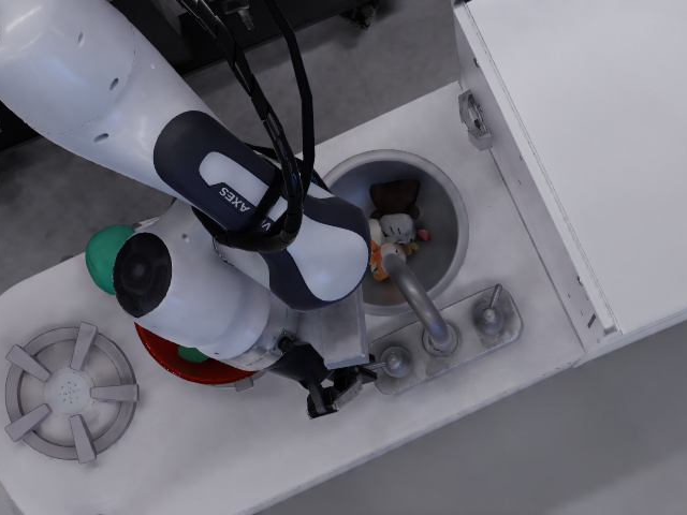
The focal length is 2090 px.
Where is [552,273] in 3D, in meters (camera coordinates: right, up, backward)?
(0.199, -0.015, -1.993)

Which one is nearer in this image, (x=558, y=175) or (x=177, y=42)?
(x=558, y=175)

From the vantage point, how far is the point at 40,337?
6.802 feet

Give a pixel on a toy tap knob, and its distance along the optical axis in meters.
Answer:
(486, 314), 1.984 meters

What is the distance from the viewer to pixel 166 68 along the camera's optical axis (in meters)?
1.590

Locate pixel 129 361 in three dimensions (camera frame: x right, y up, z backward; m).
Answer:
(-0.212, -0.103, -2.076)

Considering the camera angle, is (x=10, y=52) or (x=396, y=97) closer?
(x=10, y=52)

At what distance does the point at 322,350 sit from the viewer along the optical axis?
71.47 inches

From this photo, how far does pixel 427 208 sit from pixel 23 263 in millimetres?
637

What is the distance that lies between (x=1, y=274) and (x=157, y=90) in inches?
39.93

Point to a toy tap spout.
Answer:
[415, 292]

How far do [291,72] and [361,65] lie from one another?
0.278 feet

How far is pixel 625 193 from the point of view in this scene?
1674mm

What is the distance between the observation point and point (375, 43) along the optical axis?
2524 millimetres

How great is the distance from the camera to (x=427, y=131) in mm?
2073

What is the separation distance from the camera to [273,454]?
2.056 meters

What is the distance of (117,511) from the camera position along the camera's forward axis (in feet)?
6.769

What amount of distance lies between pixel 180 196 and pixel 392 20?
0.961 meters

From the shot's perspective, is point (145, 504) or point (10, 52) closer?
point (10, 52)
